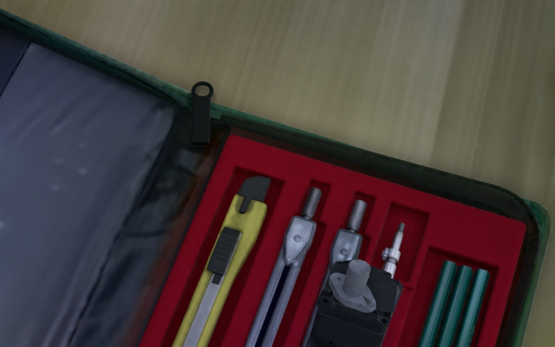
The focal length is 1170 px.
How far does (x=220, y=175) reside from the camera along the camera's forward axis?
556 millimetres

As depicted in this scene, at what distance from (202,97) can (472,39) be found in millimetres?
148

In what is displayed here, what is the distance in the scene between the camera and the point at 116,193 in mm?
552

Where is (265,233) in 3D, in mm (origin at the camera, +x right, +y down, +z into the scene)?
(-5, 28, 541)

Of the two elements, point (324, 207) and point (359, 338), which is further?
point (324, 207)

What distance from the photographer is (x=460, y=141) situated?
58.6 cm

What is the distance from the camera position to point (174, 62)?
0.60 m

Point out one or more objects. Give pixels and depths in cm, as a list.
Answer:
- yellow utility knife (194, 325): 51.9 cm
- silver compass (289, 262): 53.2 cm
- green pencil (441, 341): 51.6 cm

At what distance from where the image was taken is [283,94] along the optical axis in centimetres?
59.7

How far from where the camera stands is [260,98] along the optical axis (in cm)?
59.6

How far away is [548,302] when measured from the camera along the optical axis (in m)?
0.54

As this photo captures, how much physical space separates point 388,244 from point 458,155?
0.07m

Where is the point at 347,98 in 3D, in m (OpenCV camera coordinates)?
(0.036, -0.038, 0.597)

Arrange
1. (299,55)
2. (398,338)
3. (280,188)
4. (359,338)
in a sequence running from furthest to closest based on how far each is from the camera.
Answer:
(299,55)
(280,188)
(398,338)
(359,338)

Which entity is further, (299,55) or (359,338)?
(299,55)

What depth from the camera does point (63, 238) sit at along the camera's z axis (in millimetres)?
537

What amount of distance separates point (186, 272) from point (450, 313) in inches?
4.74

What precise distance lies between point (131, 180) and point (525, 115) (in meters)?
0.20
